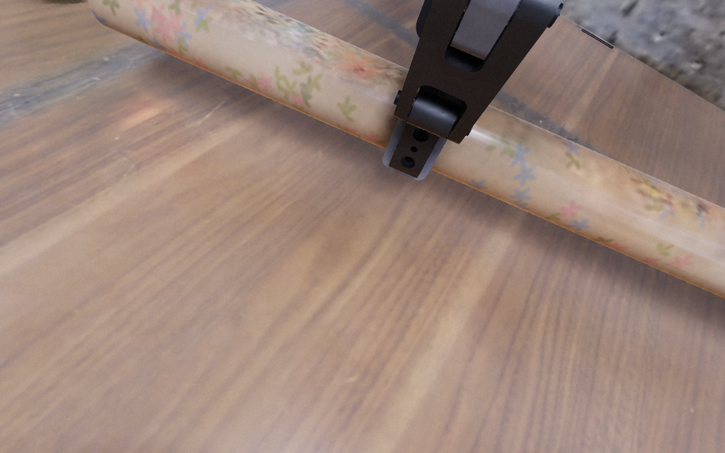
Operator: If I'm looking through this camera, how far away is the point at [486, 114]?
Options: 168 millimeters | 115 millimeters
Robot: 168 millimeters
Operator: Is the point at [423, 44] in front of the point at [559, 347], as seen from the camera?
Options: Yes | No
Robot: Yes
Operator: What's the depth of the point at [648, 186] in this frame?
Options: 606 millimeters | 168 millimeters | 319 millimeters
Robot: 168 millimeters
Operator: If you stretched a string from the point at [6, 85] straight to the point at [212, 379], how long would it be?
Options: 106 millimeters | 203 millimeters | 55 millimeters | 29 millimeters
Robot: 203 millimeters
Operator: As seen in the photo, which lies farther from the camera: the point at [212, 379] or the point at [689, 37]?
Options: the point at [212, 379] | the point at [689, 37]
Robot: the point at [689, 37]
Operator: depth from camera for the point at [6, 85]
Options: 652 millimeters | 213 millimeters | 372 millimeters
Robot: 213 millimeters
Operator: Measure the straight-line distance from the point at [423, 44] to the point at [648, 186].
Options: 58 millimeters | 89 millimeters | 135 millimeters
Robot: 135 millimeters
